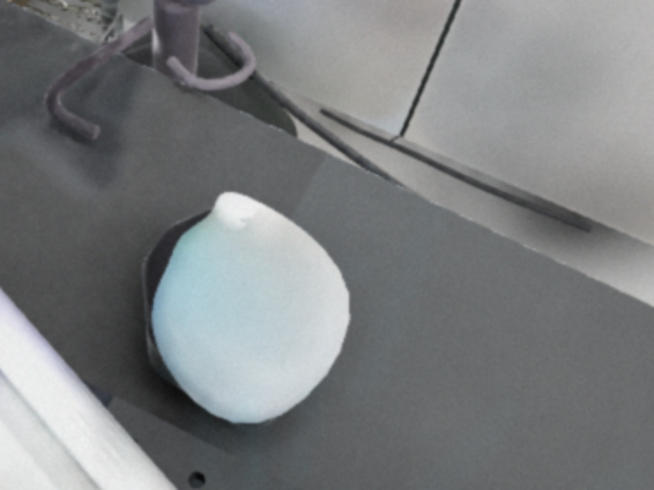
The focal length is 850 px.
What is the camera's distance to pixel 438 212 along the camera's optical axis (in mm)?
365

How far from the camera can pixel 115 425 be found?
249 millimetres

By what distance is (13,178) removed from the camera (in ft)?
1.11

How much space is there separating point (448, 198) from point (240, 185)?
0.95 meters

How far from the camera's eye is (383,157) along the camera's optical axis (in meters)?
1.29

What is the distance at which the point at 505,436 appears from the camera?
12.78 inches

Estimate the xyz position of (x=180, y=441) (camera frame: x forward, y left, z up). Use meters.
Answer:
(0.291, 0.050, -0.067)

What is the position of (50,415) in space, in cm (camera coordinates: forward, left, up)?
(24.6, 8.1, -4.9)

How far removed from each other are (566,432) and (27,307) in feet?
0.68

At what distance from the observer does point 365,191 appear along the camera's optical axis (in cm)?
36.4

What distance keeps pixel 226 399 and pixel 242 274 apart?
38 mm

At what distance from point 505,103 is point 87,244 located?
92.2 cm

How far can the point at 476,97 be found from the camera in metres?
1.18

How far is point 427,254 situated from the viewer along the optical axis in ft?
1.16

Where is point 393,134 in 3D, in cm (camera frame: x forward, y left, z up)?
(131.3, -10.2, 17.0)

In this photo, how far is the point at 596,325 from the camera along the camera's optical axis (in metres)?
0.35
